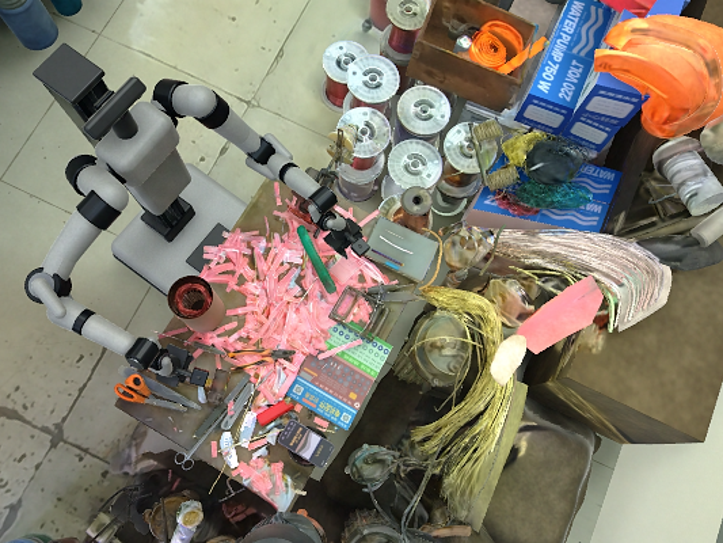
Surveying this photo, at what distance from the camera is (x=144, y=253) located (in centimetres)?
246.4

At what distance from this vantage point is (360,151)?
7.642ft

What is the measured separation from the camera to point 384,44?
2707 mm

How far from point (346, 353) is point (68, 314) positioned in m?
0.785

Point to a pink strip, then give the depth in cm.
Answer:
(239,255), 200.1 cm

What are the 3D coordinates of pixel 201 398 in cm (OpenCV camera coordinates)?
(-47.2, 37.4, 188.5)

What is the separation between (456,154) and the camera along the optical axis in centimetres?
234.5

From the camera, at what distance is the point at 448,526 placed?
1914 mm

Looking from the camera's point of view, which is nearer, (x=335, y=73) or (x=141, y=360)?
(x=141, y=360)

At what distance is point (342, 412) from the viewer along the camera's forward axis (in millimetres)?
1891

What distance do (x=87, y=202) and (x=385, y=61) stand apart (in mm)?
1323

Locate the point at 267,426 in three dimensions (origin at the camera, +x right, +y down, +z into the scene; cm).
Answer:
(-27.2, 45.2, 185.9)

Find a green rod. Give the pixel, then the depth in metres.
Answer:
(320,270), 1.979 metres

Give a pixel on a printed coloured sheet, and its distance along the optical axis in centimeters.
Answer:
(328, 391), 190.5 centimeters

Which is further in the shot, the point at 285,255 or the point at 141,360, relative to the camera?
the point at 285,255

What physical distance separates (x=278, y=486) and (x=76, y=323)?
28.58 inches

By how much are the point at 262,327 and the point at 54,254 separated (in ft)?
2.059

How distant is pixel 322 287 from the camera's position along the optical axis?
1989 mm

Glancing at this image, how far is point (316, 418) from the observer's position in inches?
74.14

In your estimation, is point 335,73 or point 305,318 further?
point 335,73
